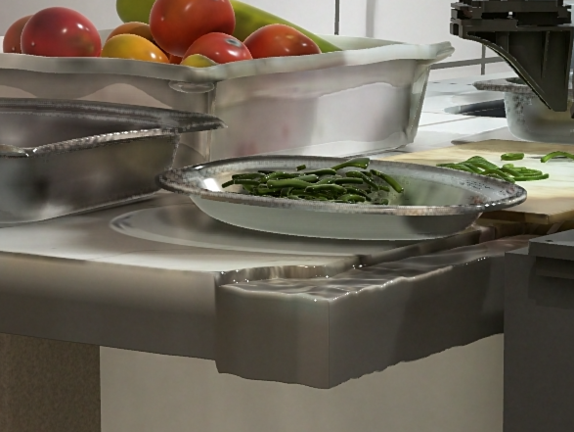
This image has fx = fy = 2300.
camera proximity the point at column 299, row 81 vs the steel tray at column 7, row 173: The steel tray at column 7, row 173.
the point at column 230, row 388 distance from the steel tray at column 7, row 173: 3.6 feet.
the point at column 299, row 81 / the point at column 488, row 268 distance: 1.6 feet.
